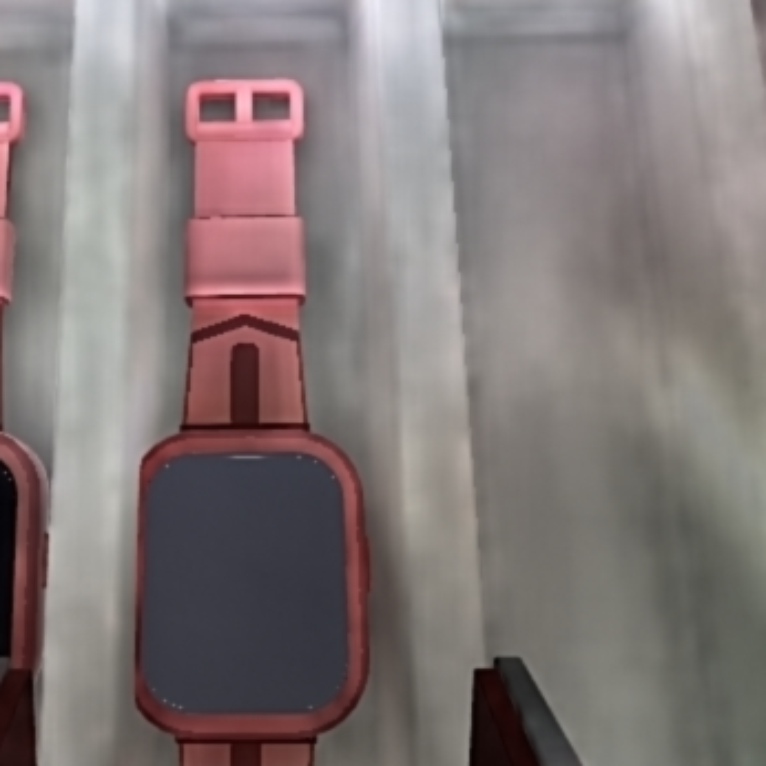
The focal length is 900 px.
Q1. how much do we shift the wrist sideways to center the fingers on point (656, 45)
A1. For point (656, 45): 84 mm to the right.

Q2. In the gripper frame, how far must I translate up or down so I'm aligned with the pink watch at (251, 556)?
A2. Go 4 mm up.

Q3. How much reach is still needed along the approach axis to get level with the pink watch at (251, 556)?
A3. Roughly 43 mm.

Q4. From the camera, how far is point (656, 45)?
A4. The depth is 188 mm.

